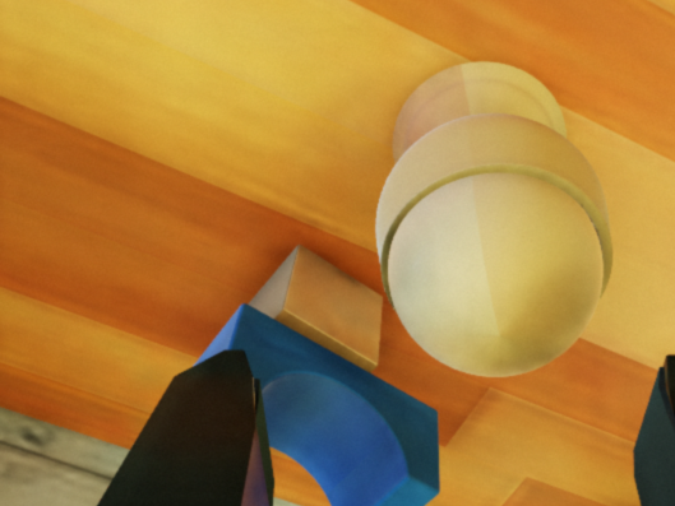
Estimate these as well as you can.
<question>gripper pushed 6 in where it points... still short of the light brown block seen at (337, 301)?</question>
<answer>No</answer>
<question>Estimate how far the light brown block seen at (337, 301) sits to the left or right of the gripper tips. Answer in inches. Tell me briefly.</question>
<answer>It's 1.0 in to the left.</answer>
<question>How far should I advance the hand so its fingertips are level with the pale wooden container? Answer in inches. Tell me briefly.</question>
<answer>Around 2.1 in to go.</answer>
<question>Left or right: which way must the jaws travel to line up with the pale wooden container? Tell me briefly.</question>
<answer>Right for the pale wooden container.</answer>
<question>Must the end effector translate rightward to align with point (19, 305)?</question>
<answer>No</answer>
